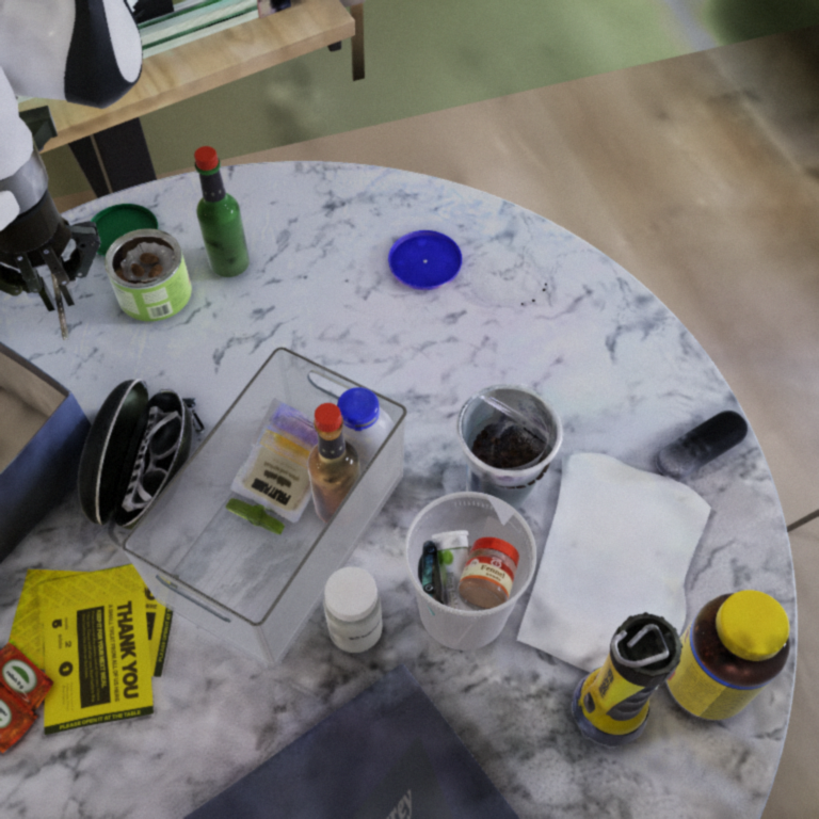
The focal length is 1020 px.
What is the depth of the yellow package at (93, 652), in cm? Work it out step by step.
Real size: about 15.1 cm
Opposite edges: (88, 571), (99, 723)
Size in the image = sqrt((99 - 88)^2 + (723 - 571)^2) = 152 px
Distance = focal length * real size / size in the image = 1020 * 15.1 / 152 = 101.3 cm
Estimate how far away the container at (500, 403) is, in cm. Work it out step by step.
Real size: about 9.6 cm
Opposite edges: (456, 422), (552, 459)
Size in the image = sqrt((552 - 456)^2 + (459 - 422)^2) = 103 px
Distance = focal length * real size / size in the image = 1020 * 9.6 / 103 = 95.1 cm
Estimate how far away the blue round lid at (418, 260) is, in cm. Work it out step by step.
Real size: about 8.9 cm
Opposite edges: (388, 260), (461, 260)
Size in the image = 461 - 388 = 73 px
Distance = focal length * real size / size in the image = 1020 * 8.9 / 73 = 124.4 cm
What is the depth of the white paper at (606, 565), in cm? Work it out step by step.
Real size: about 14.0 cm
Opposite edges: (543, 550), (683, 585)
Size in the image = sqrt((683 - 543)^2 + (585 - 550)^2) = 144 px
Distance = focal length * real size / size in the image = 1020 * 14.0 / 144 = 99.2 cm
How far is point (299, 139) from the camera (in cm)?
234.6
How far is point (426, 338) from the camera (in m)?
1.17
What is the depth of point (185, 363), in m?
1.15
